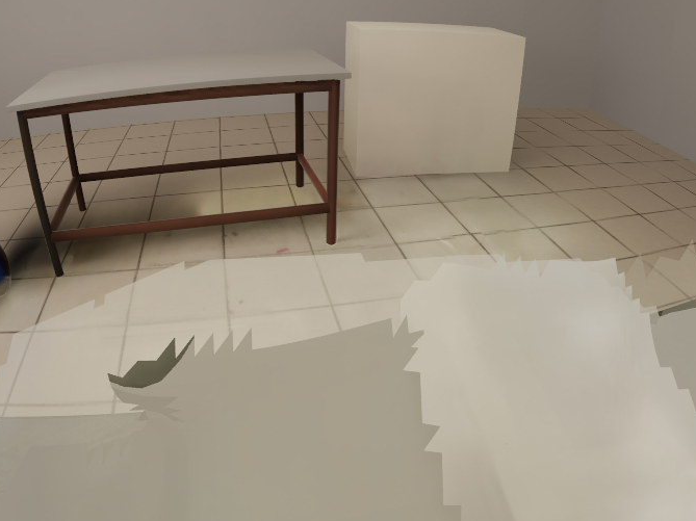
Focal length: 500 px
Point column 52, row 225 is how far from the camera?
around 1.71 m
I want to know how far point column 377, row 248 is from the camera.
around 2.02 m
In terms of depth, which comes first from the camera: point column 103, row 85 or point column 120, row 258?
point column 103, row 85
Distance of point column 214, row 81 from the lens?
around 1.54 m
How much distance separates the camera from point column 39, row 210?
around 1.59 m
